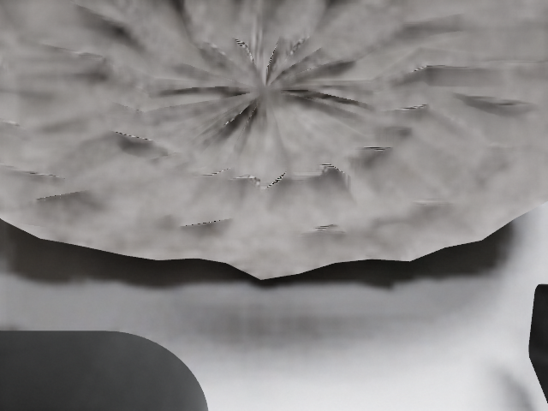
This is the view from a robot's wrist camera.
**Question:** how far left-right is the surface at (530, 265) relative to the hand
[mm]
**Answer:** For the fingers to line up with the surface at (530, 265), the hand should shift 60 mm to the right.

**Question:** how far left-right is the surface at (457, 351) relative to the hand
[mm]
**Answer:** For the fingers to line up with the surface at (457, 351), the hand should shift 39 mm to the right.

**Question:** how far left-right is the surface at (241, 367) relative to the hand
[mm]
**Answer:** For the fingers to line up with the surface at (241, 367), the hand should shift 4 mm to the left.

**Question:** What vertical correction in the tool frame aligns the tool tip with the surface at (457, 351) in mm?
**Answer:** In the wrist view, the vertical jog that puts the tool tip in line with the surface at (457, 351) is 11 mm down.

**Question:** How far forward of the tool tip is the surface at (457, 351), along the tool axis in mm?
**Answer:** The remaining forward travel before the fingers are even with the surface at (457, 351) is 8 mm.

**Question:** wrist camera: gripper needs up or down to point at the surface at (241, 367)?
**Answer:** For pointing at the surface at (241, 367), the required shift in the wrist image is down.

